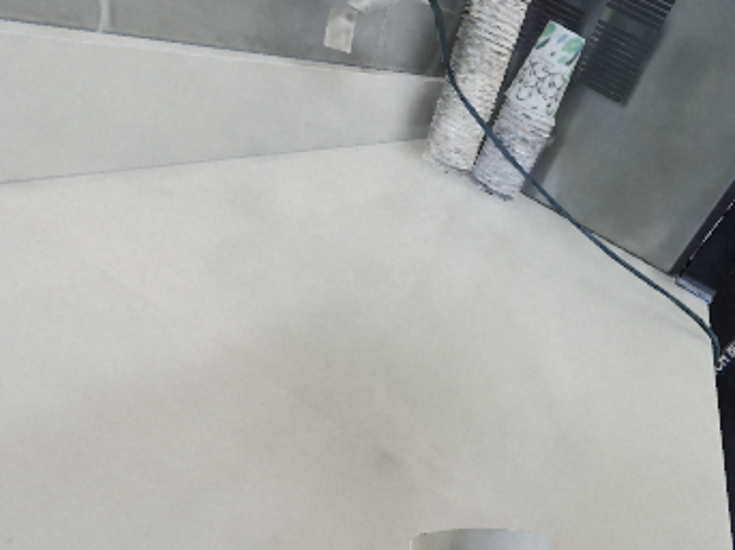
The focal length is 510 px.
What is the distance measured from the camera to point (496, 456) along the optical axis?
32.6 centimetres

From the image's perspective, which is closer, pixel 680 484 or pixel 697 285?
pixel 680 484

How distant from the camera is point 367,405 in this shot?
13.29 inches

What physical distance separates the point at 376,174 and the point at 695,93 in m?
0.497

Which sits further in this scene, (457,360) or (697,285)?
(697,285)

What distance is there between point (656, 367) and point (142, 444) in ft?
1.633

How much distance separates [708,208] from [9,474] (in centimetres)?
89.4

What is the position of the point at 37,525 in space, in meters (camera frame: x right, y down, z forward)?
(-0.130, 0.106, 0.226)

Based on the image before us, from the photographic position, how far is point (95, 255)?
39.7 cm

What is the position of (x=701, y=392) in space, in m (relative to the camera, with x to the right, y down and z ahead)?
(0.375, 0.131, 0.493)

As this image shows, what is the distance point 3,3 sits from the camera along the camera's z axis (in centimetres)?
41.1

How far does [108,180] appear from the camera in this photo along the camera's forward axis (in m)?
0.493

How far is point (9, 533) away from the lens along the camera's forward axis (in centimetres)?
22.1

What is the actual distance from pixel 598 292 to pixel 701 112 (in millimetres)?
347

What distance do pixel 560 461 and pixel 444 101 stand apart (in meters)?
0.637

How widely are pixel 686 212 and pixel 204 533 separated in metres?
0.838

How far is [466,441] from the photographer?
33.1cm

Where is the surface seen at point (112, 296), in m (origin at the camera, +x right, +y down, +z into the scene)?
(-0.153, 0.020, 0.365)

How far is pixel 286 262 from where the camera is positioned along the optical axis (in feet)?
1.528

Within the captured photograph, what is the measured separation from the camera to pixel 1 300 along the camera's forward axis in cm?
33.5
